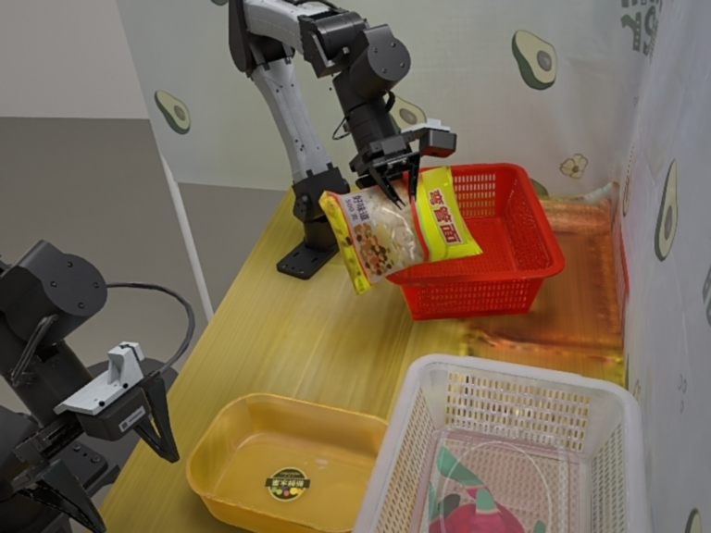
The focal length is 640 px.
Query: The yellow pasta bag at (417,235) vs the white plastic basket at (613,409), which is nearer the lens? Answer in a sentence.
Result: Of the two, the yellow pasta bag at (417,235) and the white plastic basket at (613,409), the one nearest the camera is the white plastic basket.
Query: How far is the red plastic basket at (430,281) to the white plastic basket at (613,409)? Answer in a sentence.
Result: The distance from the red plastic basket at (430,281) to the white plastic basket at (613,409) is 28.8 centimetres.
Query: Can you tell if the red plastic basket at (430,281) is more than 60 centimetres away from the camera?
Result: Yep.
